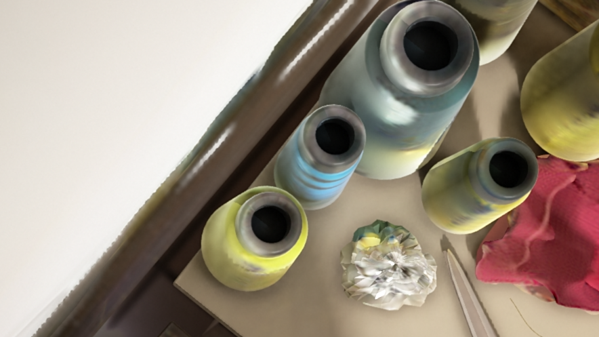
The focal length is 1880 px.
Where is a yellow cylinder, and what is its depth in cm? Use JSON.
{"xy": [263, 219], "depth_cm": 102.1}
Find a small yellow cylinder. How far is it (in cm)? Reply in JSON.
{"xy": [477, 199], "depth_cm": 103.2}
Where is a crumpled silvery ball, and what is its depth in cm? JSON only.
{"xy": [370, 260], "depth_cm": 111.2}
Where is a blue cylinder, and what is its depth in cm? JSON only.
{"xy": [328, 168], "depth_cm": 100.4}
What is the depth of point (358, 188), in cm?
114.4
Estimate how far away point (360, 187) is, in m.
1.144
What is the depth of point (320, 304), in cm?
113.4
